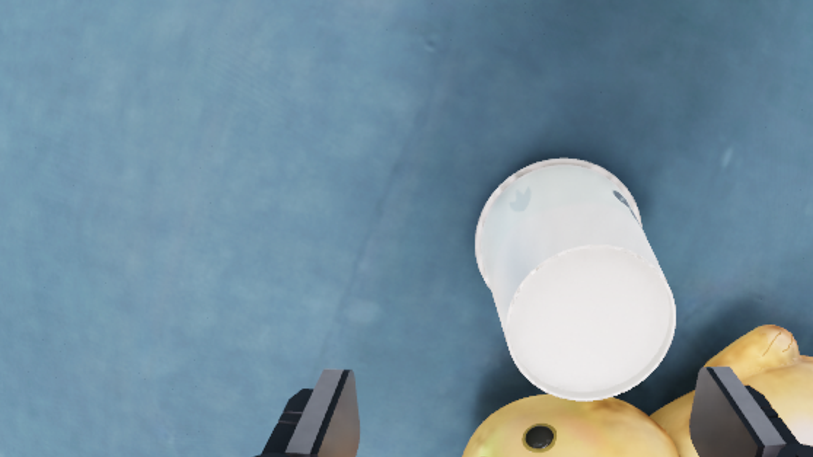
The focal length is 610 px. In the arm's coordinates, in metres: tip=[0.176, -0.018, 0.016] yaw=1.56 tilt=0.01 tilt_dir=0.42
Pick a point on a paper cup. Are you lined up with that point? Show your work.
Paper cup: at (558, 294)
Spot straight below the gripper: (519, 332)
Gap right in the image ≈ 0.012 m
Gap up in the image ≈ 0.013 m
Image right, in the arm's axes = (cos(yaw), sin(yaw)) = (cos(1.56), sin(1.56)) = (0.011, 1.000)
Image up, in the arm's axes = (-sin(yaw), cos(yaw)) = (-1.000, 0.011)
Move = gap right × image right + gap up × image up = 0.012 × (0.011, 1.000) + 0.013 × (-1.000, 0.011) = (-0.013, 0.012) m
Target = tip + move = (0.176, -0.018) + (-0.013, 0.012) = (0.163, -0.006) m
Distance to move = √((-0.013)² + 0.012²) = 0.018 m
Lined up (within 0.02 m)? 0.018 < 0.02, so yes
